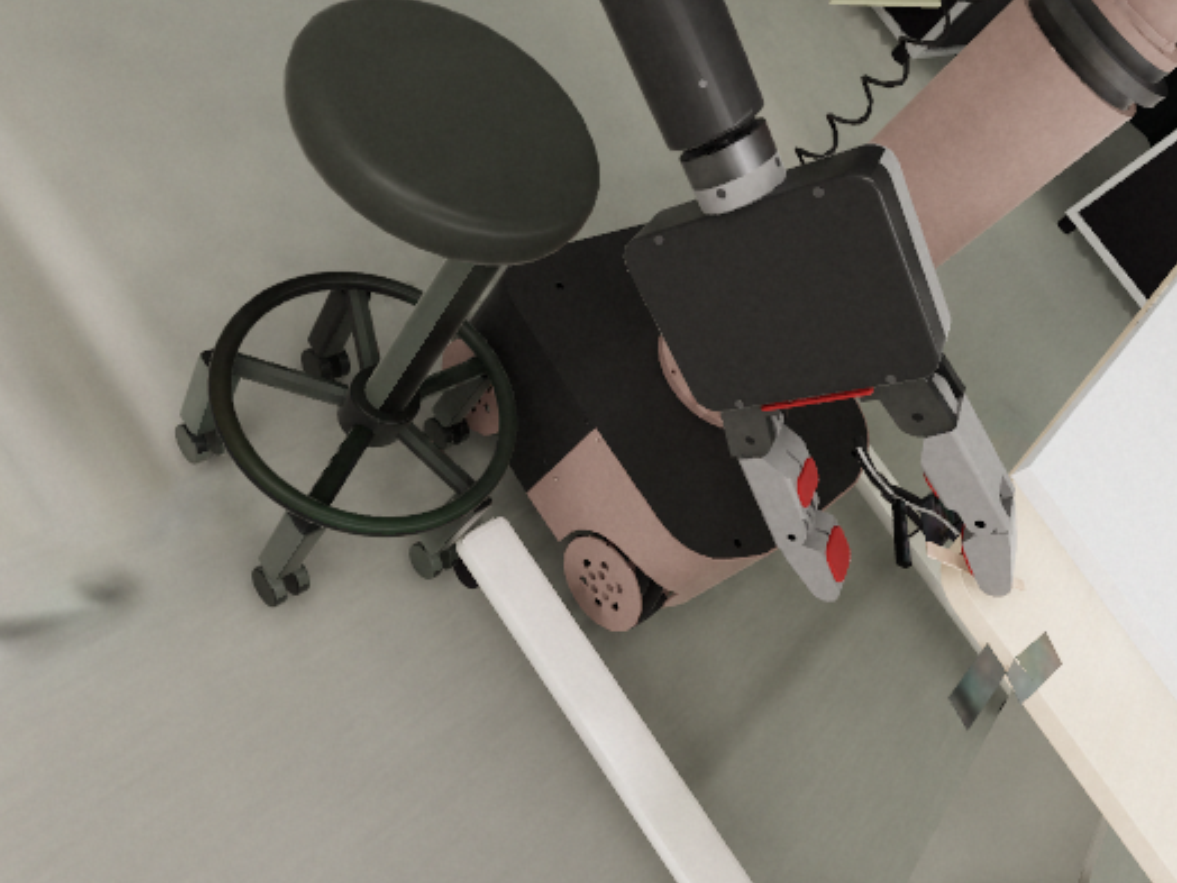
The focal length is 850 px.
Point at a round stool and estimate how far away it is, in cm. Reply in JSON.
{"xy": [479, 151], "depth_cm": 69.4}
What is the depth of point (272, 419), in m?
1.07
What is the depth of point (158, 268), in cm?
108.3
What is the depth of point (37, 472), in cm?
89.9
